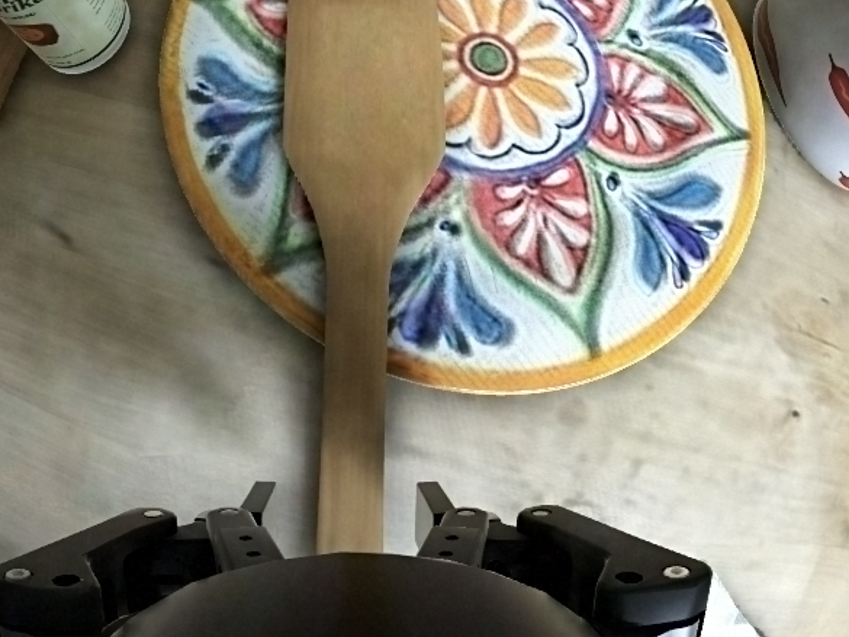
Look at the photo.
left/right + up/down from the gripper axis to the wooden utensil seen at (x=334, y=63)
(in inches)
left 0.2 in, up 6.4 in
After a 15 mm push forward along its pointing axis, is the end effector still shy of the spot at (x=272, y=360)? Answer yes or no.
yes
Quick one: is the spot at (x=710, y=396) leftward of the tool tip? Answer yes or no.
no
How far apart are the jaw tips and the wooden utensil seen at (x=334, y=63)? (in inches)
6.4 in
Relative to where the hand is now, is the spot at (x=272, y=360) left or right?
left
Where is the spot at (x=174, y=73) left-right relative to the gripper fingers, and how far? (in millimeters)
left 67 mm
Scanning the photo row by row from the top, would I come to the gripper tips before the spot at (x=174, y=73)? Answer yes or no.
no
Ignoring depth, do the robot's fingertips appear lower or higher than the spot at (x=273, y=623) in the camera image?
higher
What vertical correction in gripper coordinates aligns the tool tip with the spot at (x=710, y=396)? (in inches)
up 1.1 in
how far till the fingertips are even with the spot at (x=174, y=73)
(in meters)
0.011 m
